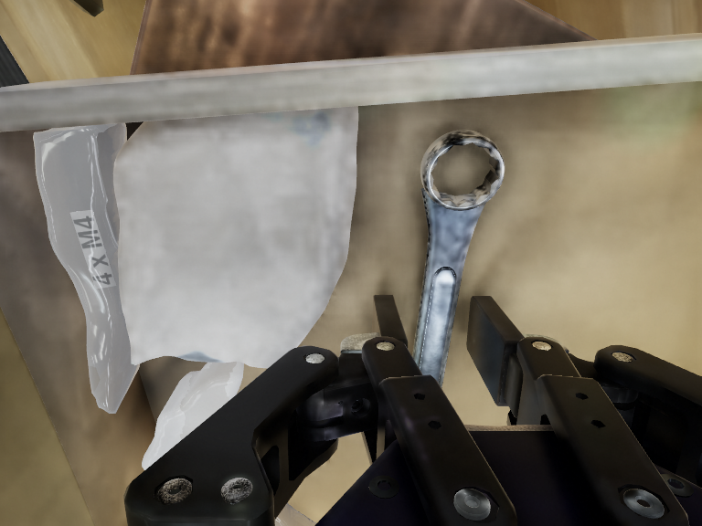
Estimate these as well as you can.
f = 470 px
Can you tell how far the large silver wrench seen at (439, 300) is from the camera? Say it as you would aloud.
Seventeen centimetres.
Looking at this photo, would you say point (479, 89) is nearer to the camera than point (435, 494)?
Nope.
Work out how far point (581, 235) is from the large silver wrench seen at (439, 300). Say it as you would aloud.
Five centimetres.
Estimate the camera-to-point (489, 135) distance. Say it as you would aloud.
Fifteen centimetres.
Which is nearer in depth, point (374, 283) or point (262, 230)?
Point (262, 230).
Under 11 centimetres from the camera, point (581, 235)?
Nope.
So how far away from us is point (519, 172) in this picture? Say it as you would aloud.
Fifteen centimetres.
